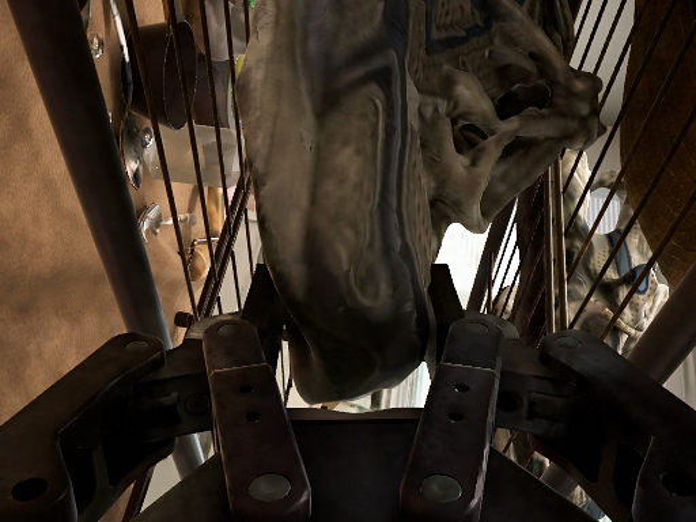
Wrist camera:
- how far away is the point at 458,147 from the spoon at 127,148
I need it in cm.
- about 42.0 cm
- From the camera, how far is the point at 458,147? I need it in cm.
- about 23.3 cm
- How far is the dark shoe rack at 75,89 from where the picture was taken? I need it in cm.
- about 16.9 cm
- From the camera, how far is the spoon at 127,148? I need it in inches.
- about 23.2 in
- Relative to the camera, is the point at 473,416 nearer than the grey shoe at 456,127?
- yes
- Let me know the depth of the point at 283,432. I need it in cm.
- about 11.9 cm
